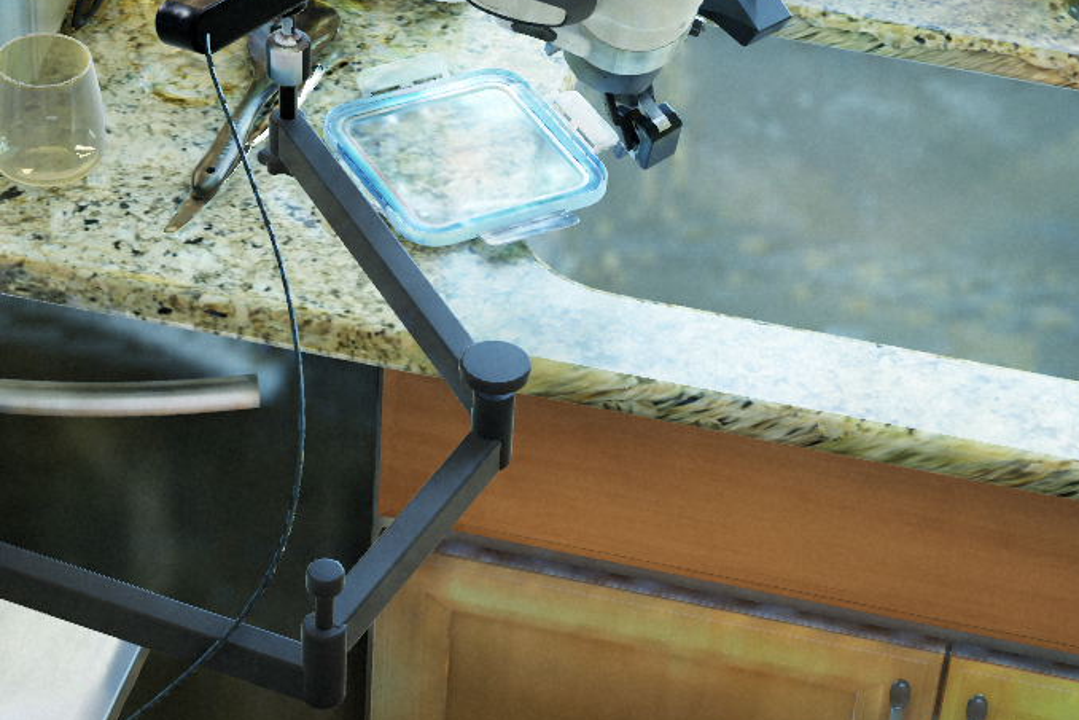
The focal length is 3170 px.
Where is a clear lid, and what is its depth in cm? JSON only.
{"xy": [452, 163], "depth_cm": 230.5}
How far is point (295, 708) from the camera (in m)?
2.458
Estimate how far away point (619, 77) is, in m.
2.115
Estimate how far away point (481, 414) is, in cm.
176.3
